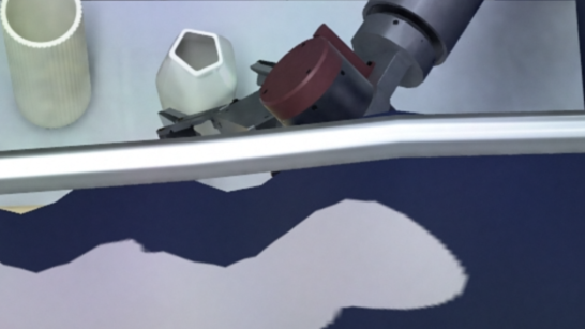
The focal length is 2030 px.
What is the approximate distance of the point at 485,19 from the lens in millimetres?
2126

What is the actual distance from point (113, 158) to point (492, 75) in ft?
4.364

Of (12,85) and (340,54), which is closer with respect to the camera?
(340,54)

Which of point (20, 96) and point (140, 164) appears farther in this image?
point (20, 96)

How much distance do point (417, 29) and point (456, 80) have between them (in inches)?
24.29

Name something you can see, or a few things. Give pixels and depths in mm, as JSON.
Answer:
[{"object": "white cylindrical vase", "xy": [43, 73], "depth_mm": 1929}]

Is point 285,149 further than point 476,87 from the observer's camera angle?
No

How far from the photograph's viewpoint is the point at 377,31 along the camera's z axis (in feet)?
4.849

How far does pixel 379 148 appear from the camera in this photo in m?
0.814

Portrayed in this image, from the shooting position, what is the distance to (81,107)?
6.718 feet

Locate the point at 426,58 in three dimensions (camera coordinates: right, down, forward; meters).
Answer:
(0.098, -0.078, 1.486)

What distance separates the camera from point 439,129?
81.5cm

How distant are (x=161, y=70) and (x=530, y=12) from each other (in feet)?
1.464

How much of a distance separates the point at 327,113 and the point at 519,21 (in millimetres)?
732

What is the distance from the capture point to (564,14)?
213.2cm

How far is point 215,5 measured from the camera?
2.120 metres

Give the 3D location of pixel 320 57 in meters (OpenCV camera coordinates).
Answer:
(0.020, -0.076, 1.431)

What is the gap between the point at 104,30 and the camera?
210.5cm
